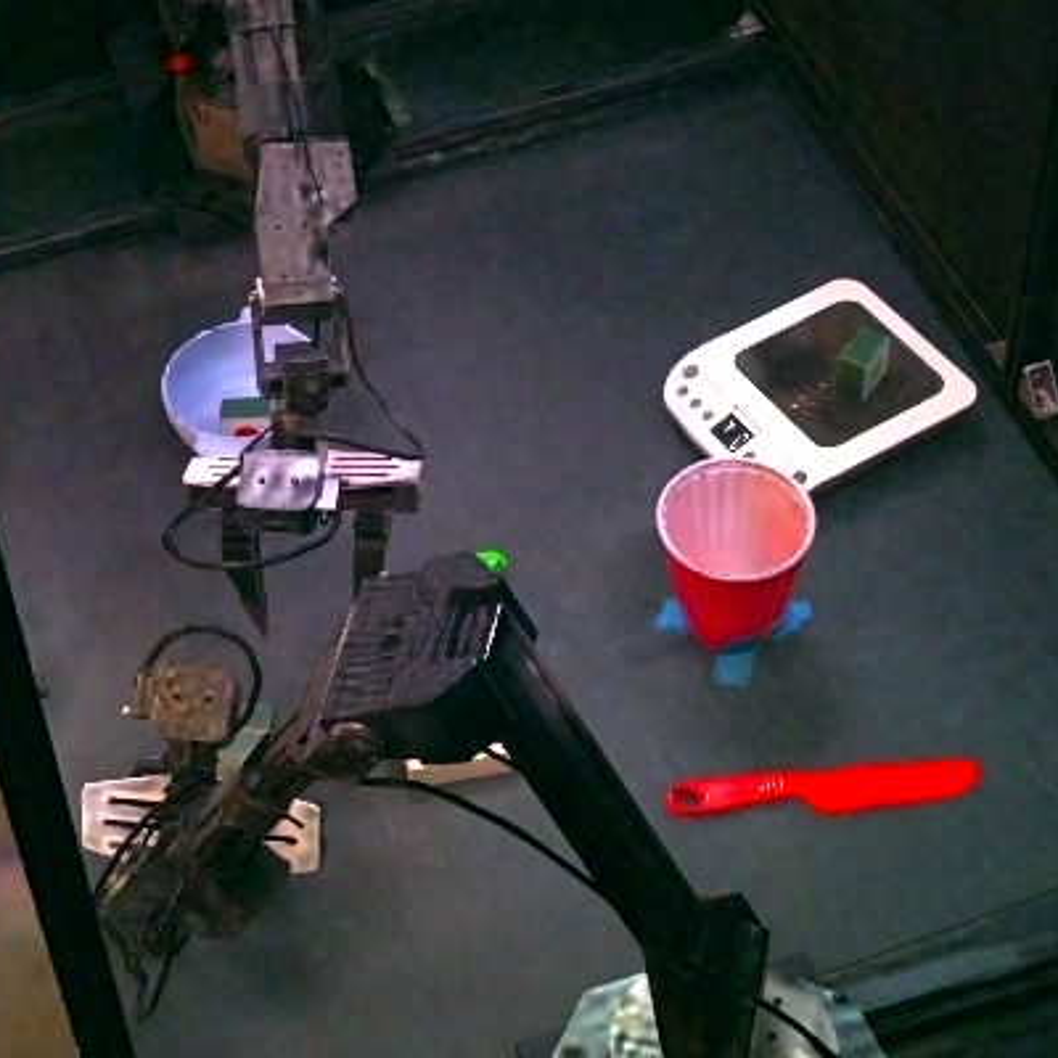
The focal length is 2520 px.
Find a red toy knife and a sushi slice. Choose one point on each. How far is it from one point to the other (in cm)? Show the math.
Red toy knife: at (837, 786), depth ≈ 160.9 cm
Sushi slice: at (866, 374), depth ≈ 175.9 cm
Gap in the image plane ≈ 27.9 cm
Depth gap = 175.9 - 160.9 = 15.0 cm
Total distance = √(gap in the image plane² + depth gap²) = √(27.9² + 15.0²) = 31.7 cm
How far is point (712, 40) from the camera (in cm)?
207.8
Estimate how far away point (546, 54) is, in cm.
212.2
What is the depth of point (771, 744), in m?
1.640
